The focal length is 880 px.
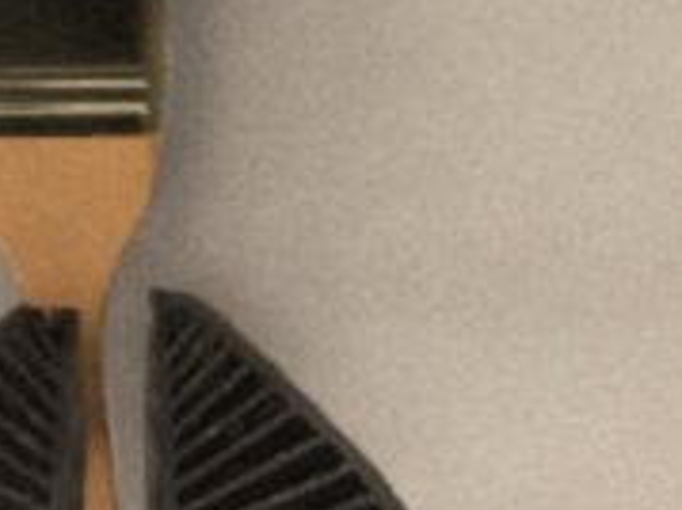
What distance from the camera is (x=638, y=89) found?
12.5cm

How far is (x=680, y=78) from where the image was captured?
0.412 feet

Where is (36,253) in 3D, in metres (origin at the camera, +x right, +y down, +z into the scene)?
(-0.035, 0.000, 0.096)

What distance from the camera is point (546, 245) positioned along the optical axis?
13.9 centimetres

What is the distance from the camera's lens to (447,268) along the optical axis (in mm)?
138

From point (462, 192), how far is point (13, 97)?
68 mm

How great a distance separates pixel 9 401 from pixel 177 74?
4.6 centimetres

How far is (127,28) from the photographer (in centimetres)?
8.2

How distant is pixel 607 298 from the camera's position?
0.148 meters

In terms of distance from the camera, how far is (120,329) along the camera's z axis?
0.436ft

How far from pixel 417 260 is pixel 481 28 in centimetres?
3.6

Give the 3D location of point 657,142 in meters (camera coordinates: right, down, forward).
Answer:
(0.040, -0.015, 0.131)

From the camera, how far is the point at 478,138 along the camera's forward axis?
0.410 feet
